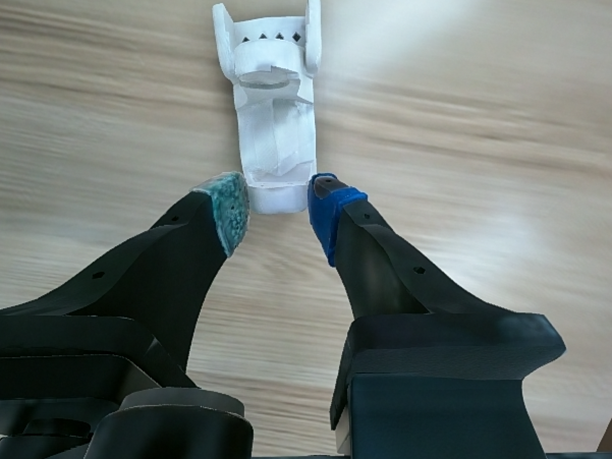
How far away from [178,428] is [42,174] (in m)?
0.20

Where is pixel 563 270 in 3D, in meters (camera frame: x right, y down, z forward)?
(0.160, 0.025, 0.184)

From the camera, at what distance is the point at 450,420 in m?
0.05

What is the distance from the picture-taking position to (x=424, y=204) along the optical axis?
17.2cm

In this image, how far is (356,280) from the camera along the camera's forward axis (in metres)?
0.09

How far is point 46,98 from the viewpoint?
151 millimetres

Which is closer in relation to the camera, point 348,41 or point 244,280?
point 348,41

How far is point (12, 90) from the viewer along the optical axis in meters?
0.15

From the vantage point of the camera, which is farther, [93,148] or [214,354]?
[214,354]

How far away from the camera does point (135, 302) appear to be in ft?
0.20

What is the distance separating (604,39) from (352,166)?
14.5cm

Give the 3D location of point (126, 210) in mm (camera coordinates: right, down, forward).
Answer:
(-104, -11, 166)

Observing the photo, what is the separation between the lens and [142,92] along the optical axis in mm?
152

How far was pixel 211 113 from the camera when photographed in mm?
156

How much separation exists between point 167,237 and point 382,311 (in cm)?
5.4

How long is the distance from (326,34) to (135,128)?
0.373 ft
